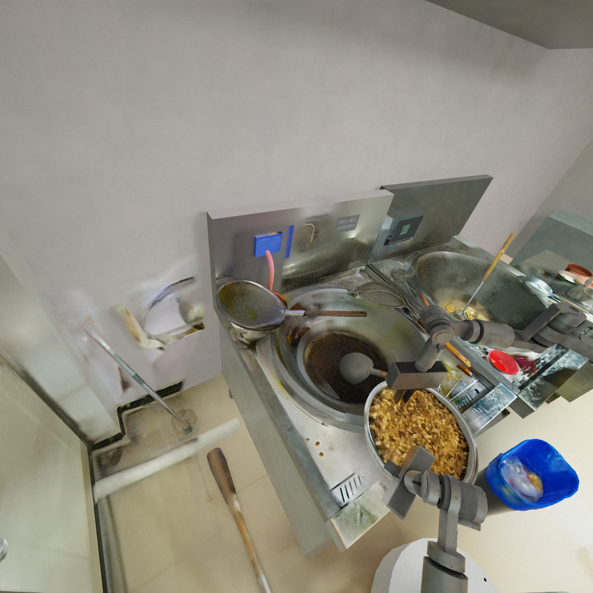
[request] Range to the long-handled cooking utensil at (258, 303)?
a: 4.3 ft
b: 8.2 ft
c: 15.6 ft
[reply] a
[request] Is the long thin rod at (180, 426) more distant from the camera than 6.8 ft?
a: Yes
b: No
[reply] b
[request] Tell me which of the large wire skimmers at (397, 299) and the surface at (46, 50) sits nearer to the lens.
a: the surface at (46, 50)
b: the large wire skimmers at (397, 299)
[reply] a
[request] Depth of the surface at (330, 511) from the viewer?
a: 1.3 ft
b: 2.8 ft
[reply] b
[request] Find the distance between the surface at (438, 163) and the camera.
a: 8.6 ft
b: 5.9 ft
c: 12.4 ft
d: 17.9 ft
[reply] b
[request] How far off is the ladle at (356, 368) from whoever took this picture?
a: 8.3 ft
b: 4.5 ft
[reply] b
